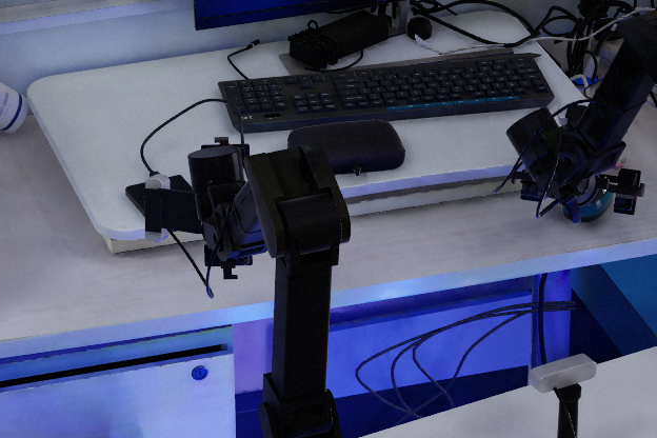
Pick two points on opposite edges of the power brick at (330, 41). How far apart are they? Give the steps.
Actual size ≈ 14.9 cm
Edge pixels: (289, 50), (388, 29)
Size in the image = sqrt((388 - 289)^2 + (50 - 29)^2) = 101 px
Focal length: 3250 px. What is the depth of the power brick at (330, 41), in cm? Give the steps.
Depth = focal length * actual size / size in the image = 3250 * 14.9 / 101 = 479.5 cm
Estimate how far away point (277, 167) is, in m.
3.518
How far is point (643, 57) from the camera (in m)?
3.829
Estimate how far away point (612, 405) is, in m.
3.856
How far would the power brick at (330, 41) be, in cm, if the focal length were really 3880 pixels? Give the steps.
Depth = focal length * actual size / size in the image = 3880 * 14.9 / 101 = 572.4 cm
